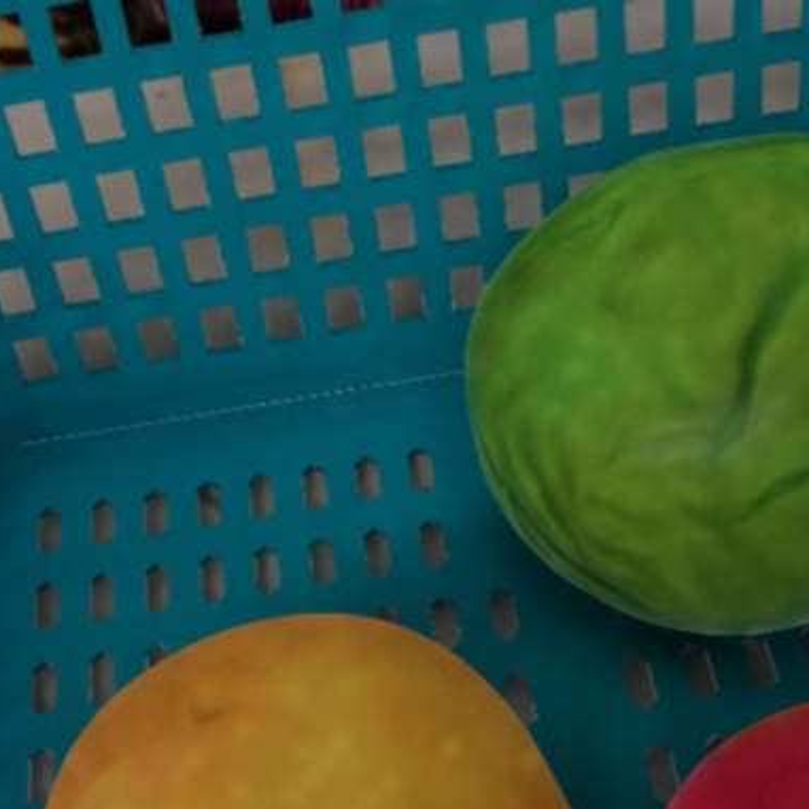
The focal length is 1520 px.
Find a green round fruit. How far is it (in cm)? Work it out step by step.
Pixel: (782, 429)
Edges: (695, 144), (764, 632)
Size in the image = √((764 − 695)² + (632 − 144)²) = 493 px
Real size ≈ 6.5 cm
Distance from the camera = focal length × real size ÷ size in the image = 1520 × 6.5 ÷ 493 = 20.0 cm
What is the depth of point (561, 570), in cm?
21.2
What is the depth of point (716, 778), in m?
0.161
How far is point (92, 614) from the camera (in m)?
0.245
